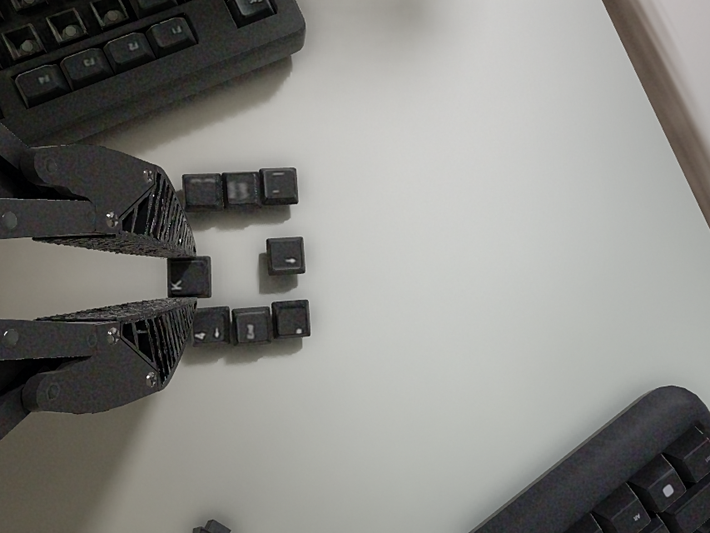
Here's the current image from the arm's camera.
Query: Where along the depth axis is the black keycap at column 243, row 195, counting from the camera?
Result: About 8.5 inches.
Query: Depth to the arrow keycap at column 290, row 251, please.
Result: About 8.6 inches.
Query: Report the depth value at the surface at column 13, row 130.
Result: About 7.3 inches.
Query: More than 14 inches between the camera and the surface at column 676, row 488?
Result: No.
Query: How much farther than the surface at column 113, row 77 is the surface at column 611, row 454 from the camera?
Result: About 1.8 inches.
